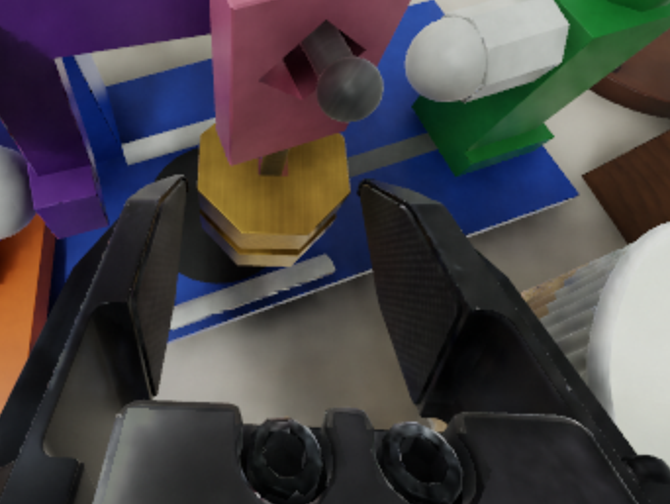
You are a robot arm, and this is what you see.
**Question:** What depth would a depth sensor at the camera report for the hanger @ (x=279, y=91) in inches? A rough figure will do. Digits only.
**Answer:** 2

**Question:** Compute the depth of the white rounded cylinder @ (x=498, y=44) in camera coordinates. (Unit: inches) A rough figure will do. Digits only.
**Answer:** 4

**Question:** How far into the scene is the weight @ (x=287, y=255), counting from the camera in inches? A rough figure will do. Digits only.
**Answer:** 4

